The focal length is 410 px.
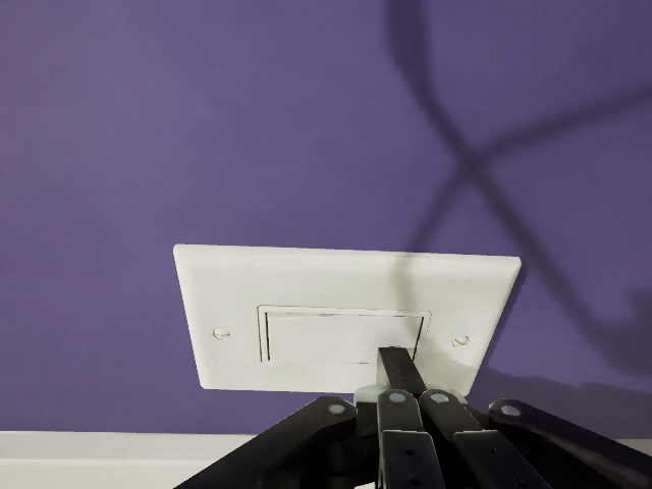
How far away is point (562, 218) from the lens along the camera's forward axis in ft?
0.47

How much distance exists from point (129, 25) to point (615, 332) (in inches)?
8.23

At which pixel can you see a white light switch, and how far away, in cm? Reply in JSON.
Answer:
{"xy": [387, 282], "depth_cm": 14.9}

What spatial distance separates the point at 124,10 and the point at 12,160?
0.06 metres

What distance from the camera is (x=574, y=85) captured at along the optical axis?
11.7 cm

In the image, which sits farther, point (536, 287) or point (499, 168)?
point (536, 287)

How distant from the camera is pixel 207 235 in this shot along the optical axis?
0.474ft

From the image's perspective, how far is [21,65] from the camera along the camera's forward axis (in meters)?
0.11

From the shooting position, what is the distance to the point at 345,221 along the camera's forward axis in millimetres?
142

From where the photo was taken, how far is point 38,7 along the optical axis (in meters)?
0.10

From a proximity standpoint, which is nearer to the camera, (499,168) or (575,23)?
(575,23)

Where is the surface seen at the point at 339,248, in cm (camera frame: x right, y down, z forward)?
(0.5, 0.1, 14.8)

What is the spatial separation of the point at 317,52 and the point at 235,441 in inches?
7.45

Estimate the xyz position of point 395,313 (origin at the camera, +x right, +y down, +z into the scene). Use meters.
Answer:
(0.027, 0.026, 0.157)

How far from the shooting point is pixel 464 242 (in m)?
0.15

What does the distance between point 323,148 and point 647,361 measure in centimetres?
17.7

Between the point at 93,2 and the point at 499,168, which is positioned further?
the point at 499,168

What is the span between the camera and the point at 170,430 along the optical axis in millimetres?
213
